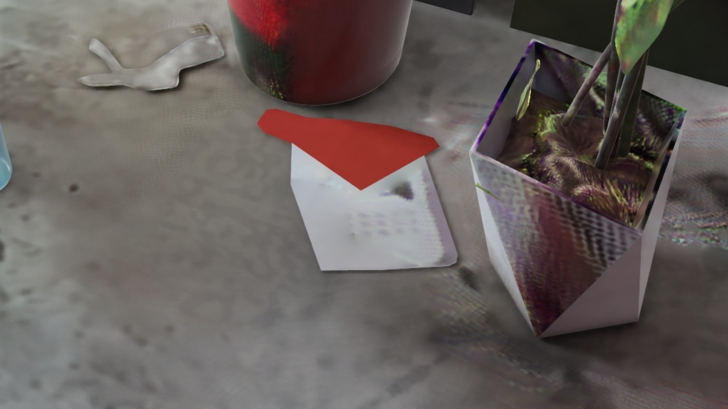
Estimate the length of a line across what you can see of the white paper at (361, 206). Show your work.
Actual span ~ 14.1 cm
Endpoints: (298, 206), (440, 206)
Span in pixels = 440 - 298 = 142 px
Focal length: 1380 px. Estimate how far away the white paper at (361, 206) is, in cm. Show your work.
Depth = focal length * actual span / span in pixels = 1380 * 14.1 / 142 = 137.0 cm
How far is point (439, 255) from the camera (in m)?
1.337
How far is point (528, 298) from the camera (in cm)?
124.0
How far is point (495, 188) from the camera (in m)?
1.149
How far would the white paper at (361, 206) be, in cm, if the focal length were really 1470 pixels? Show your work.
Depth = focal length * actual span / span in pixels = 1470 * 14.1 / 142 = 146.0 cm
